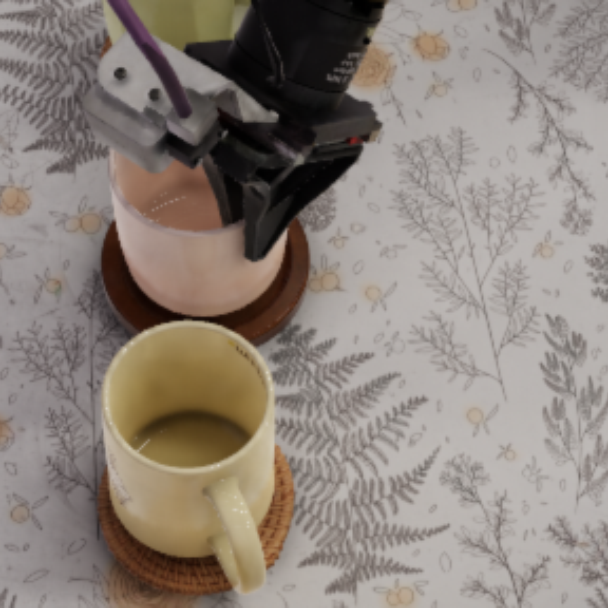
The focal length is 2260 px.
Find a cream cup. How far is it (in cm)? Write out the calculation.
Pixel: (195, 378)
Edges: (187, 320), (187, 556)
Apparent span = 556 - 320 = 236 px
Actual span ~ 12.0 cm
Depth = focal length * actual span / apparent span = 2260 * 12.0 / 236 = 114.9 cm
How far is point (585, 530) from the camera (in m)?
1.135
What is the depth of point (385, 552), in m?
1.128
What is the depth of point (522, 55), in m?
1.281
